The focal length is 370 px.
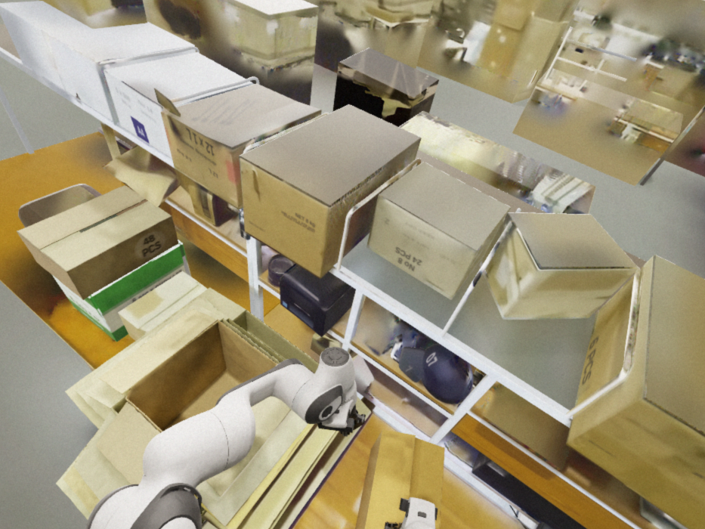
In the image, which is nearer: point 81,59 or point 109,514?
point 109,514

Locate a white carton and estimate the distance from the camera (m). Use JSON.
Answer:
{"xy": [78, 48], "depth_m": 1.335}

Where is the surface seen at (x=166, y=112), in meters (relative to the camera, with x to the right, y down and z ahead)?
(-0.572, -0.470, 1.161)

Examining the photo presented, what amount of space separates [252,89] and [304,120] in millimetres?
280

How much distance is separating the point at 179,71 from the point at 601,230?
1.55 m

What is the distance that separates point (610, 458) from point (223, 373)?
1278mm

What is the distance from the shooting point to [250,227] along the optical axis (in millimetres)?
1132

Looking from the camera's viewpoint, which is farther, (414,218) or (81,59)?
(81,59)

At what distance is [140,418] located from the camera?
3.406 feet

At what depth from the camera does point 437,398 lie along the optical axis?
3.917 feet

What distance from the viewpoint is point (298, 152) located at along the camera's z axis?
1027 millimetres

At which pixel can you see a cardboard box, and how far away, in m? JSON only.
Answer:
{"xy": [437, 225], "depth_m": 0.998}

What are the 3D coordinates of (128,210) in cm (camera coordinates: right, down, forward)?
(-84.4, -20.6, 143.2)

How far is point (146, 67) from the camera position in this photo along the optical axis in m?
1.36

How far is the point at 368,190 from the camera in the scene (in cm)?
104.6

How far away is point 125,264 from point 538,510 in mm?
1716

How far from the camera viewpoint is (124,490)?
24.64 inches

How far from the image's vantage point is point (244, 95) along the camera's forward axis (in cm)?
132.3

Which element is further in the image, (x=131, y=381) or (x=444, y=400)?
(x=444, y=400)
